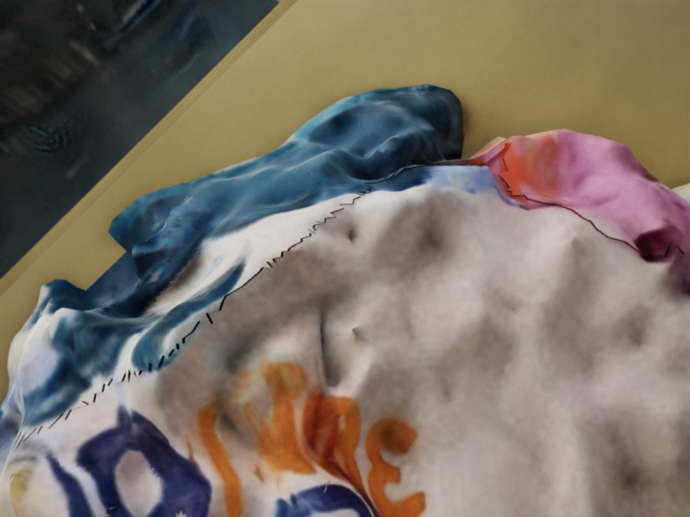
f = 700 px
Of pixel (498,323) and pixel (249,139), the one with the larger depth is pixel (249,139).
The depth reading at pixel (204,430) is 9.7 inches.
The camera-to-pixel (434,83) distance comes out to 16.2 inches.
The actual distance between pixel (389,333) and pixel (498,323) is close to 1.8 inches.
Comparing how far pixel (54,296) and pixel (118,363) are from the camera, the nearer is pixel (118,363).
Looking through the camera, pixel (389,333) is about 10.4 inches away.
